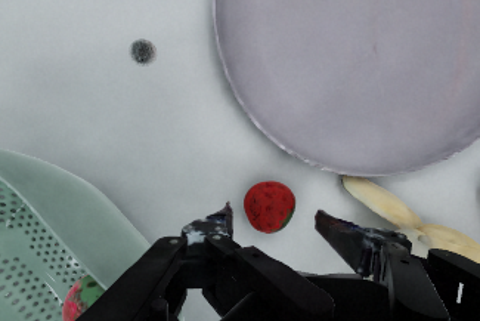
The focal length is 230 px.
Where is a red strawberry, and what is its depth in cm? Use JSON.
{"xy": [269, 212], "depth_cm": 17.9}
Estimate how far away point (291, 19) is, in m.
0.192
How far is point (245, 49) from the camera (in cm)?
19.6
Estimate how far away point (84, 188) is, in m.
0.165
